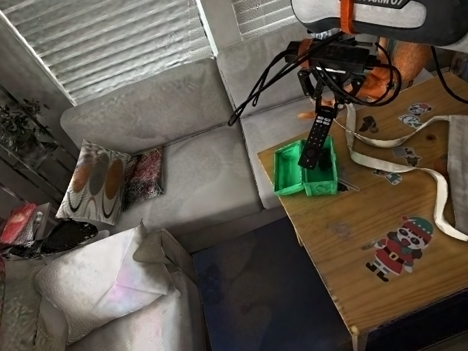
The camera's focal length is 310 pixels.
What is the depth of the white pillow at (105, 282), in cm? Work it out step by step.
Real span ≈ 41.8 cm
Opposite edges: (54, 306), (151, 262)
Span in pixels = √((151 - 54)² + (306 - 262)²) = 107 px
Distance = focal length × real span / span in pixels = 310 × 41.8 / 107 = 121.1 cm
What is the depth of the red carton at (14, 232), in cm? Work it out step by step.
Real span ≈ 23.4 cm
Opposite edges: (9, 248), (25, 206)
Span in pixels = √((25 - 9)² + (248 - 206)²) = 45 px
Distance = focal length × real span / span in pixels = 310 × 23.4 / 45 = 161.2 cm
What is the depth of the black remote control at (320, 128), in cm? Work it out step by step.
Real span ≈ 15.4 cm
Opposite edges: (305, 168), (329, 106)
Span in pixels = √((329 - 305)² + (168 - 106)²) = 66 px
Distance = focal length × real span / span in pixels = 310 × 15.4 / 66 = 72.3 cm
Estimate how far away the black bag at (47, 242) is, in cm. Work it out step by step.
Real span ≈ 34.7 cm
Opposite edges: (17, 255), (91, 224)
Span in pixels = √((91 - 17)² + (255 - 224)²) = 80 px
Distance = focal length × real span / span in pixels = 310 × 34.7 / 80 = 134.5 cm
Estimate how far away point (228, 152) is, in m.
1.674
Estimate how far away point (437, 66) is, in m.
0.393
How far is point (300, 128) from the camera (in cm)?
163.5
